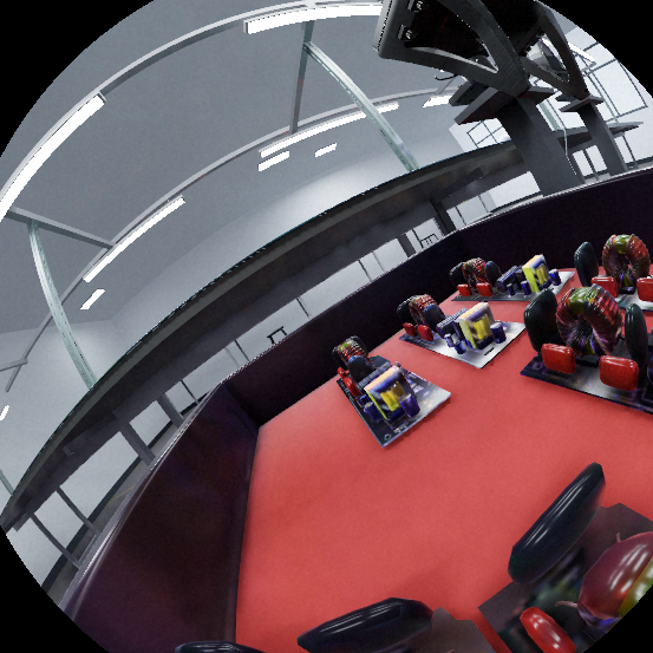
When the circuit board at pixel (383, 389) and the metal post at pixel (392, 142) are compared by camera distance, the farther is the metal post.
The distance between the camera and pixel (524, 439) comes out to 4 in.
With pixel (526, 535) set to zero depth, pixel (371, 347) sits at 14 in.
The range from the camera to pixel (76, 444) is 20 in.
Between the metal post at pixel (392, 142) and pixel (76, 444), the distance is 60 in.
From the lens, pixel (374, 455) is about 7 in away.
